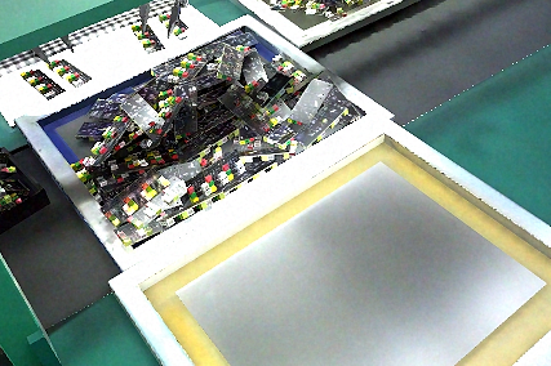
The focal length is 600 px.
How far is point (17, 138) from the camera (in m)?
1.070
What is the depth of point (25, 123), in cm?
106.6
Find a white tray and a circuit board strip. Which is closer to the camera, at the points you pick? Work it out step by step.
White tray: pixel (311, 30), depth ≈ 122.4 cm
Circuit board strip: pixel (109, 142), depth ≈ 100.1 cm
Depths: 100.1 < 122.4
Closer: circuit board strip
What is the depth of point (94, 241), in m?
0.897
